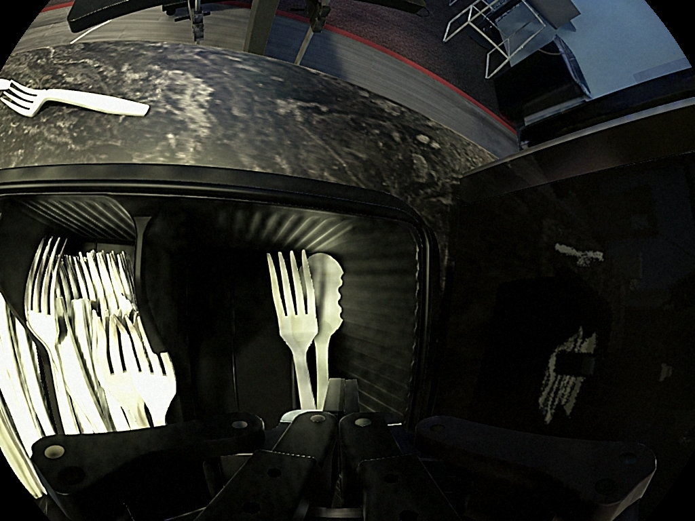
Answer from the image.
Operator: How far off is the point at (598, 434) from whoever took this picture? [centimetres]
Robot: approximately 7.4 cm
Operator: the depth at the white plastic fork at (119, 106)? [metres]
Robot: approximately 0.119 m
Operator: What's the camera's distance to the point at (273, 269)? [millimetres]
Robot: approximately 147 mm
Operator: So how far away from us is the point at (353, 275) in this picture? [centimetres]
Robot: approximately 15.6 cm
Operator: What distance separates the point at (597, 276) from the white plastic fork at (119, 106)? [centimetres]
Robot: approximately 30.9 cm
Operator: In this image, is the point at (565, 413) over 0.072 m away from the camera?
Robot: yes
